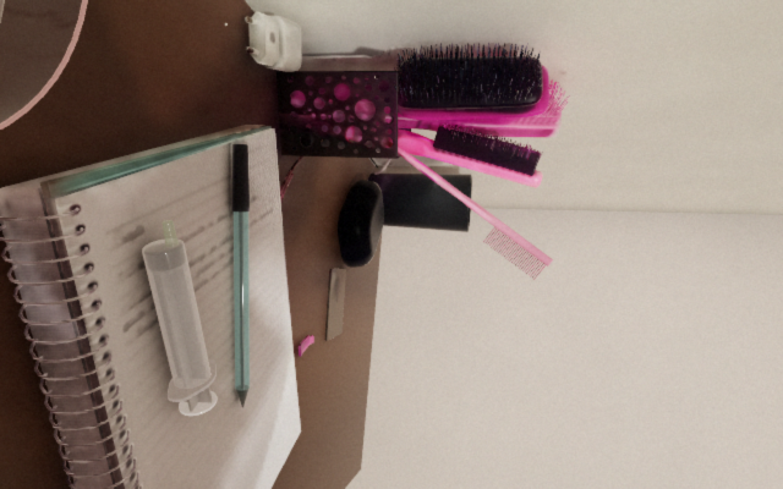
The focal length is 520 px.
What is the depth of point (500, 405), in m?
1.019
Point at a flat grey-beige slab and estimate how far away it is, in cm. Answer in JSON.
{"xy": [334, 323], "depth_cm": 62.8}
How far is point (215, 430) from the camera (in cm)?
32.0
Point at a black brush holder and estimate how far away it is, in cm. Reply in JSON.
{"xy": [302, 142], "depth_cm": 48.9}
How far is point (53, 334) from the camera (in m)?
0.213
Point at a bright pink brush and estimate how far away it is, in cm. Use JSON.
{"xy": [515, 170], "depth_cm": 43.1}
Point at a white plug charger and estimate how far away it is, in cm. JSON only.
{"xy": [270, 33], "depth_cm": 37.5}
